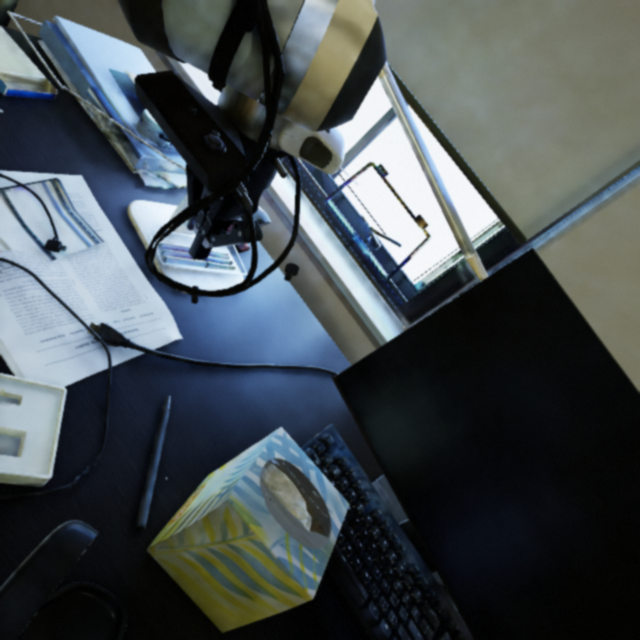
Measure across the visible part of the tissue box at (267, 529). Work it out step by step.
Real span ≈ 16.8 cm
Opposite edges: (192, 599), (325, 477)
Span in pixels = √((325 − 192)² + (599 − 477)²) = 180 px
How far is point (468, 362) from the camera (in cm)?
57.0
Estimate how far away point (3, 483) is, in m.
0.391
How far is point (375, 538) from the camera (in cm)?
62.3
